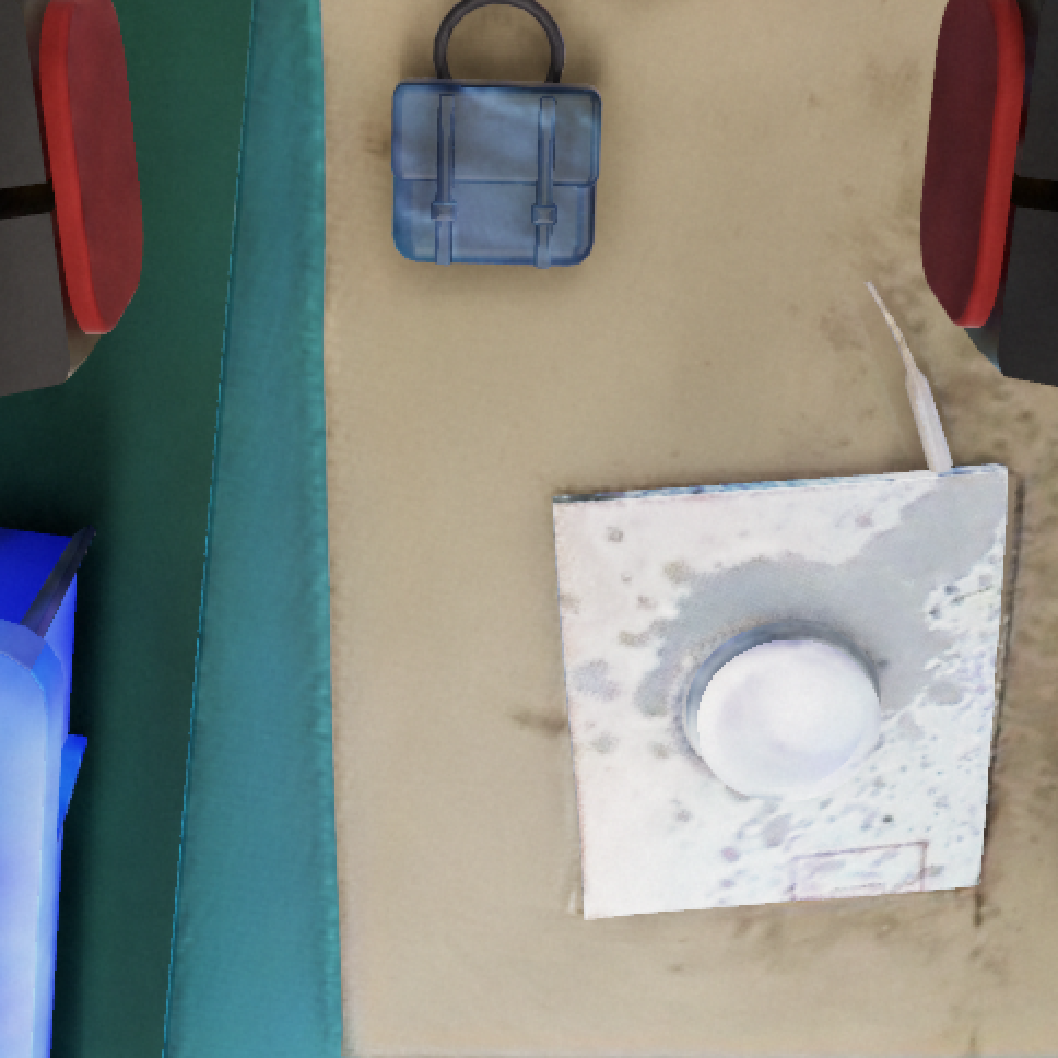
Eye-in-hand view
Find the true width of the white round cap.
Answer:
Approximately 46 mm
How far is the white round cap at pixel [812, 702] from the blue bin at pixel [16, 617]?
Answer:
Approximately 184 mm
